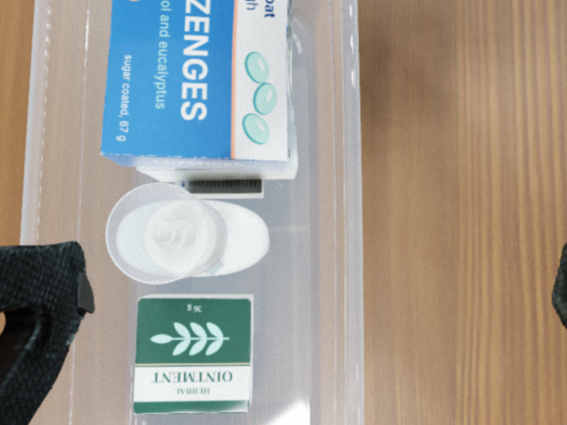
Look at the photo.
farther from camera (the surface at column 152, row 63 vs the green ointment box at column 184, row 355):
the green ointment box at column 184, row 355
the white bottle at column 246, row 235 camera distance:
16.6 cm
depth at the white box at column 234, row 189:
24.0 cm
